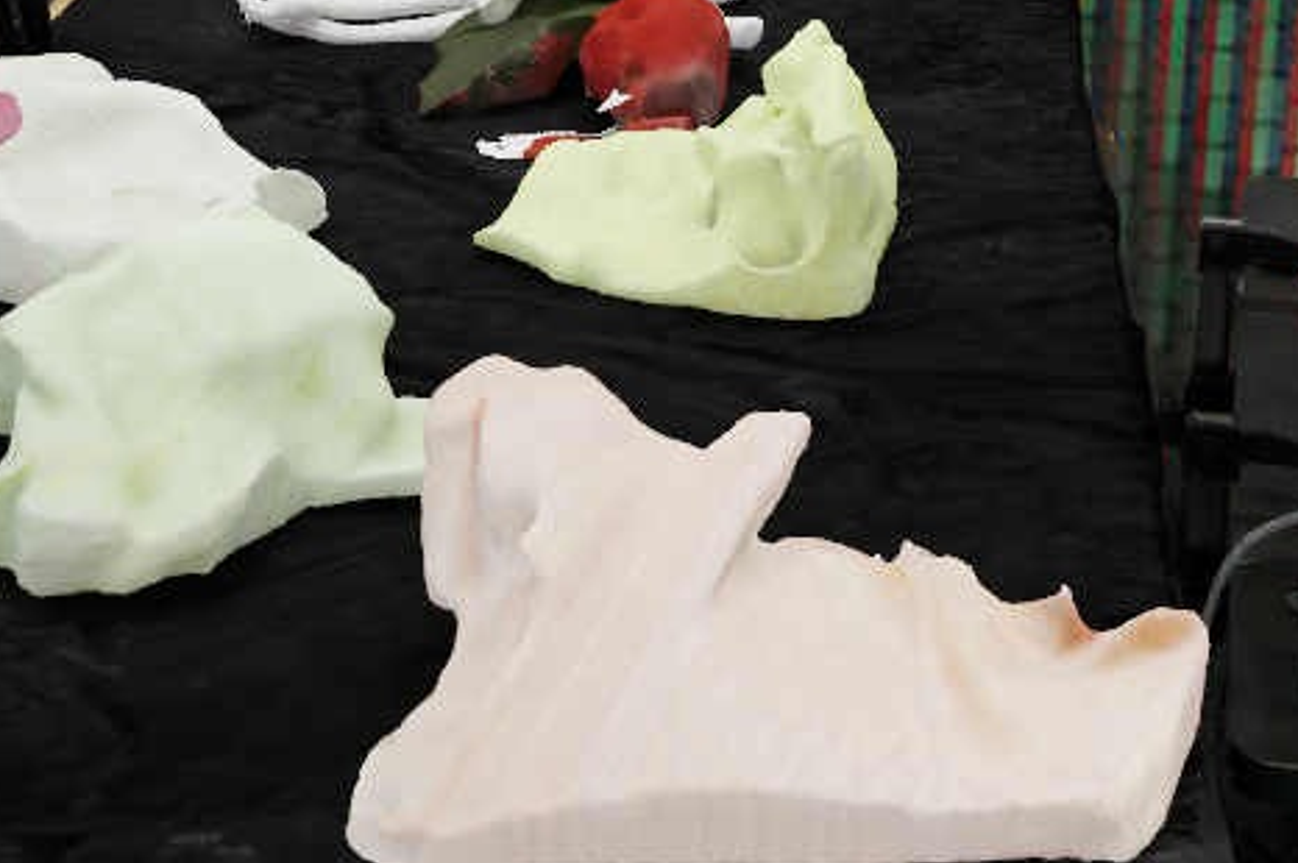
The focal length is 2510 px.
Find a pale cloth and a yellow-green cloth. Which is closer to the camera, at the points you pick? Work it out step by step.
Pale cloth: pixel (561, 736), depth ≈ 78.1 cm
Yellow-green cloth: pixel (708, 240), depth ≈ 112.6 cm
Comparison: 78.1 < 112.6
Answer: pale cloth
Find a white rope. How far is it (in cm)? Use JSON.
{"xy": [291, 15], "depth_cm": 139.8}
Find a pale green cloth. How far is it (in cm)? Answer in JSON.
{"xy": [107, 379], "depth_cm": 92.8}
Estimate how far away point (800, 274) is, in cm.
110.9
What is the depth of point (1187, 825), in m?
0.809
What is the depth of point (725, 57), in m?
1.318
